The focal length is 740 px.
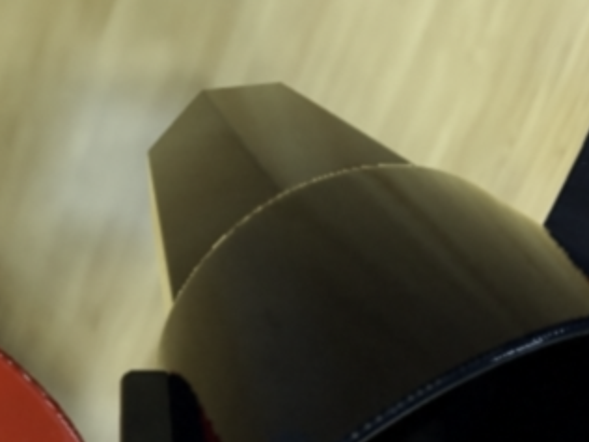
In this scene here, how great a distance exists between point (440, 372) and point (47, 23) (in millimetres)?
173

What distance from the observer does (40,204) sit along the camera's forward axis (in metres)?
0.222

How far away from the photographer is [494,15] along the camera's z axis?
0.244 m

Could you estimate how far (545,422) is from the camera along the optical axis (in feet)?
0.416

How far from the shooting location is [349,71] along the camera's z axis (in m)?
0.236

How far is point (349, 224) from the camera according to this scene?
94 mm

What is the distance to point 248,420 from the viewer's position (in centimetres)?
7.5

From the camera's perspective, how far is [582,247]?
4.623 ft

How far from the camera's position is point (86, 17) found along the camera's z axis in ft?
0.661

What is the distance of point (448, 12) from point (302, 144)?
0.127 m

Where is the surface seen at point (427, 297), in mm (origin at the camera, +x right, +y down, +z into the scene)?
(14, 8, 75)

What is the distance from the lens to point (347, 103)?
24.1 cm

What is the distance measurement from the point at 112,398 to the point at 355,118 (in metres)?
0.135

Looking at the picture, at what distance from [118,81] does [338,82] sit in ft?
0.233

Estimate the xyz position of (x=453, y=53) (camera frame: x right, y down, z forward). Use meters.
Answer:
(0.056, -0.056, 0.245)

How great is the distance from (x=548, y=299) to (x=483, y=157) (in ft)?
0.669

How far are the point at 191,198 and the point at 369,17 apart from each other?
117 mm

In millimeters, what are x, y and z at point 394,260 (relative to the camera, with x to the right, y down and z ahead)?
(11, 4, 84)
